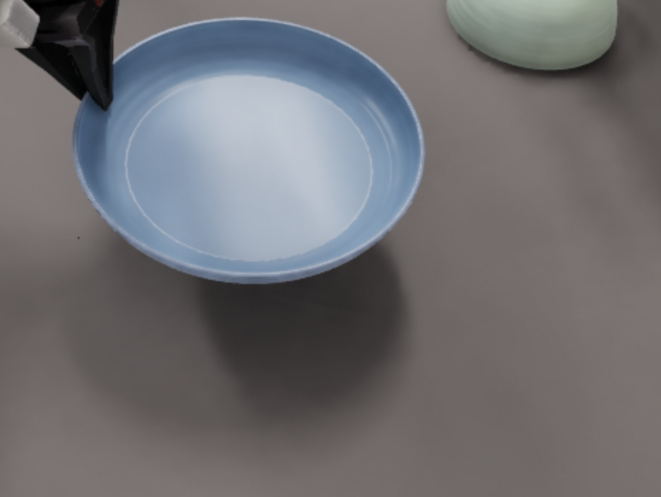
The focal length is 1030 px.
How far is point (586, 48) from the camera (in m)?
0.768
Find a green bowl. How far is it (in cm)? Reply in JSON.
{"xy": [555, 7], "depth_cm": 74.8}
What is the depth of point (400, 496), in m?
0.537
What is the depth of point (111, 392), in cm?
56.2
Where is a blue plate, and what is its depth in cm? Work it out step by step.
Location: (197, 186)
Edge pixels: (72, 150), (424, 150)
Span in the image = 424 - 72 = 352 px
True span ~ 19.9 cm
Distance from the camera = focal length * true span / span in the image = 1030 * 19.9 / 352 = 58.2 cm
